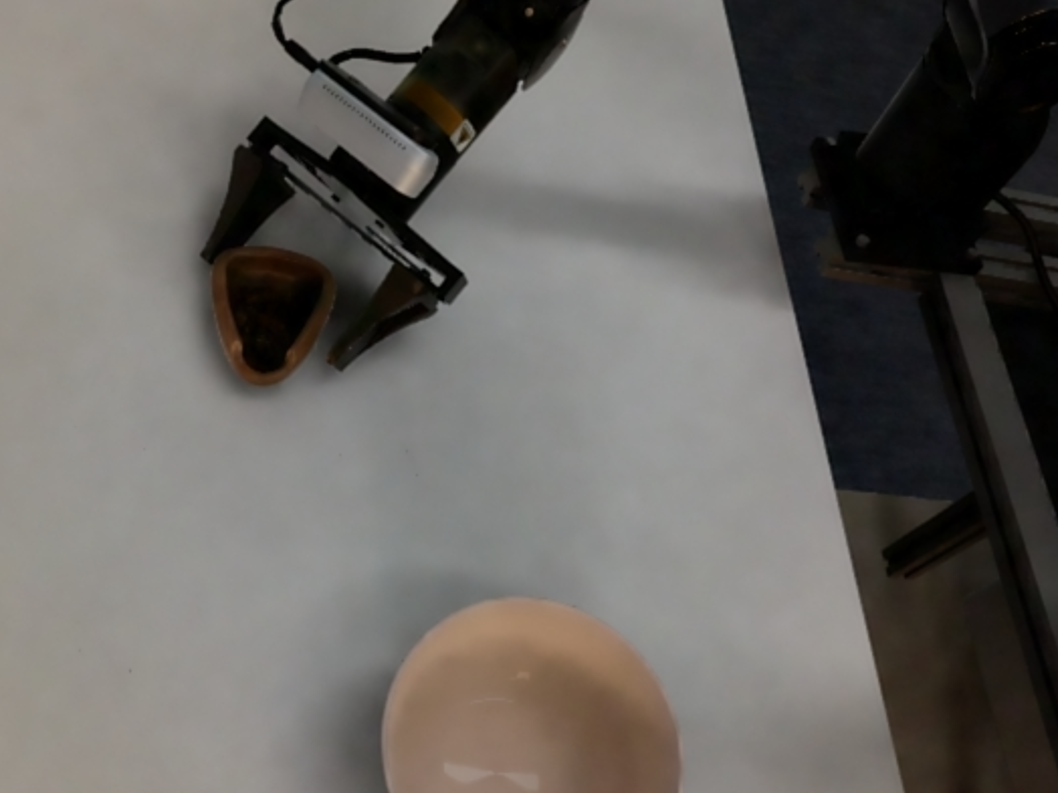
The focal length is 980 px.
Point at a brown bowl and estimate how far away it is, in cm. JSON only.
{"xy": [273, 271], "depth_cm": 62.5}
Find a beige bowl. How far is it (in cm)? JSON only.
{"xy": [527, 745], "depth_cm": 52.6}
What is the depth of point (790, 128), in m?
2.08
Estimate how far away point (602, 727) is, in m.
0.52
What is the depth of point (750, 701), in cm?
57.6
